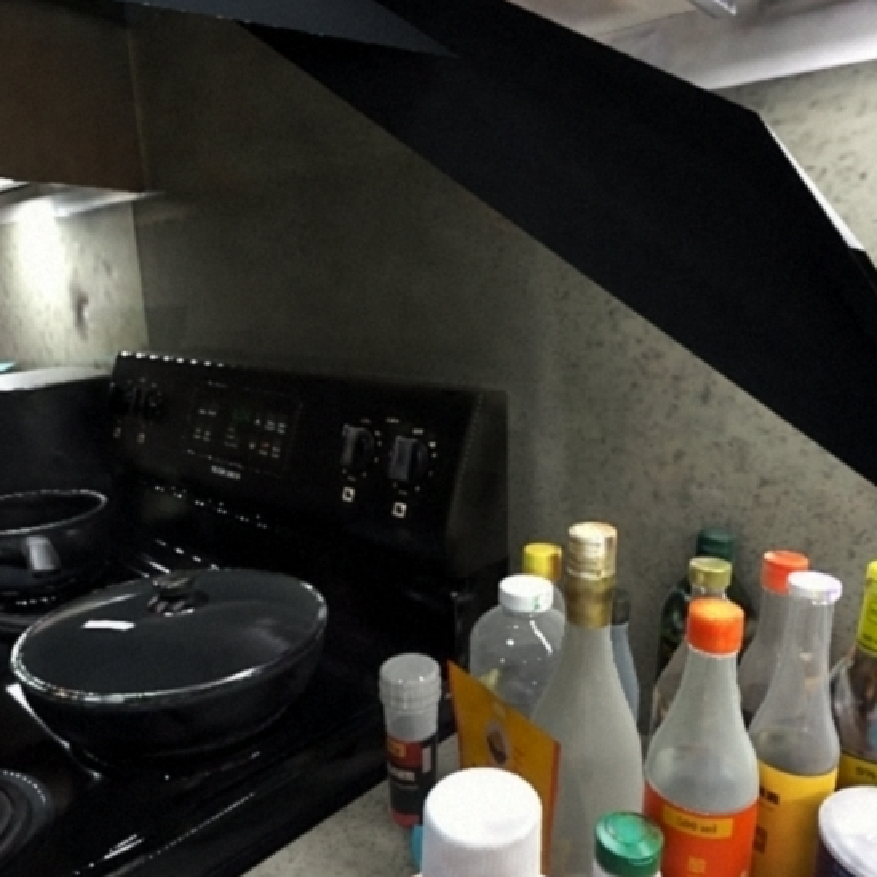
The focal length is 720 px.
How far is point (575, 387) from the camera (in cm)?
68.7
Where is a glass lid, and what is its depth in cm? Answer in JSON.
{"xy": [235, 626], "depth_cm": 63.2}
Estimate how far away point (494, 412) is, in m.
0.685
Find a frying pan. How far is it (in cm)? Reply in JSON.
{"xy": [117, 724], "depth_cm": 55.2}
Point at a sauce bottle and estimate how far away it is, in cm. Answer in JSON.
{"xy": [711, 847], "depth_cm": 42.7}
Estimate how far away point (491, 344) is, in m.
0.743
